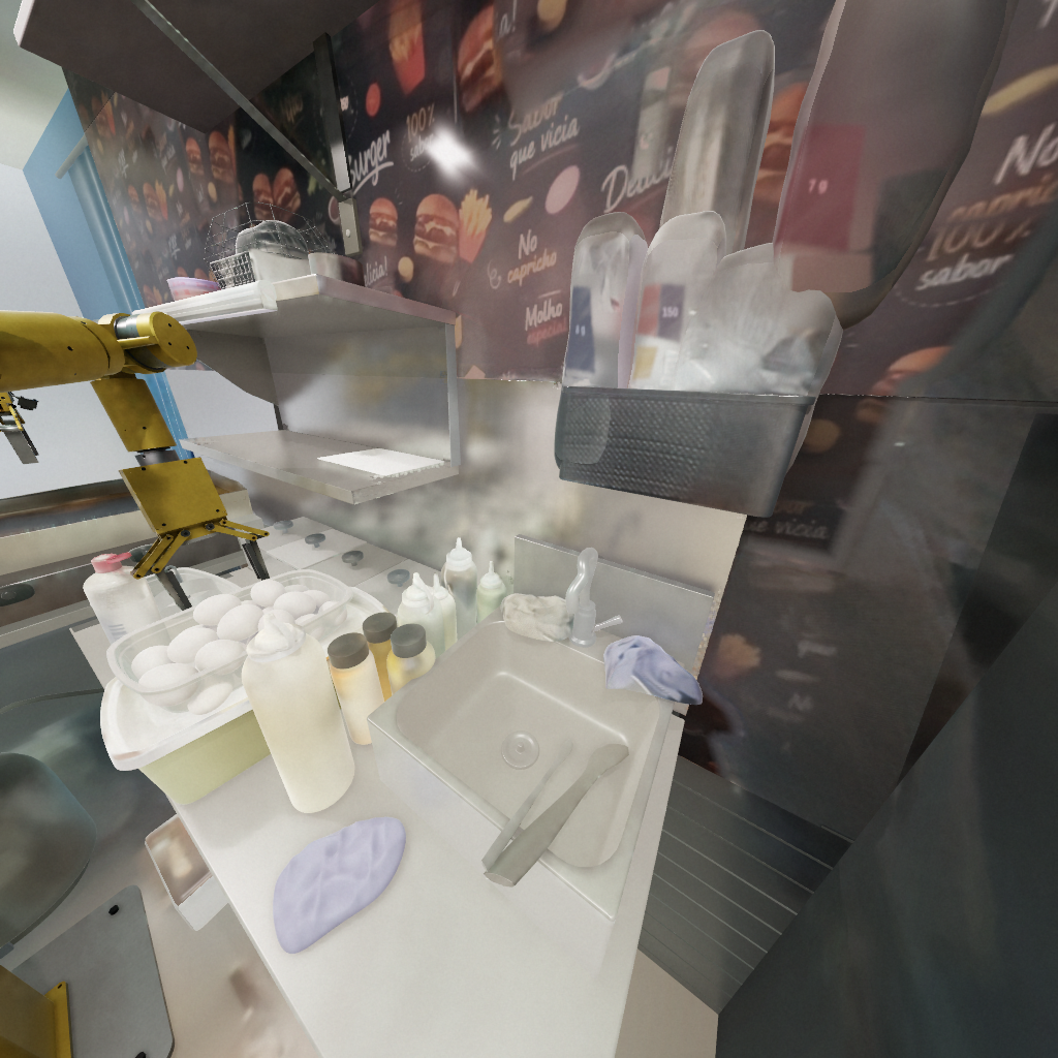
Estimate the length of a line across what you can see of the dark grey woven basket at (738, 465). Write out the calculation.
Physical span ≈ 10.8 cm
Opposite edges: (684, 503), (689, 391)
Span in pixels = √((689 − 684)² + (503 − 391)²) = 112 px
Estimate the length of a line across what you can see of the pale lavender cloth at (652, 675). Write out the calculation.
Physical span ≈ 7.0 cm
Opposite edges: (649, 694), (659, 645)
Span in pixels = √((659 − 649)² + (694 − 645)²) = 50 px
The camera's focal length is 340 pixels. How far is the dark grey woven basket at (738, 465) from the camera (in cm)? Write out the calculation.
Distance = focal length × physical span ÷ span in pixels = 340 × 10.8 ÷ 112 = 32.8 cm
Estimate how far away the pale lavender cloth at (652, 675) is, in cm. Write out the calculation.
Distance = focal length × physical span ÷ span in pixels = 340 × 7.0 ÷ 50 = 47.6 cm
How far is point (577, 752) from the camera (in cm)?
48.6
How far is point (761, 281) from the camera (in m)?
0.275
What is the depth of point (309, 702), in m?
0.369
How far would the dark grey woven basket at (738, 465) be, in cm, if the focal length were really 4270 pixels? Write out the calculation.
Distance = focal length × physical span ÷ span in pixels = 4270 × 10.8 ÷ 112 = 411.8 cm
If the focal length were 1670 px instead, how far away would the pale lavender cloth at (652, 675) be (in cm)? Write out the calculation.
Distance = focal length × physical span ÷ span in pixels = 1670 × 7.0 ÷ 50 = 233.8 cm
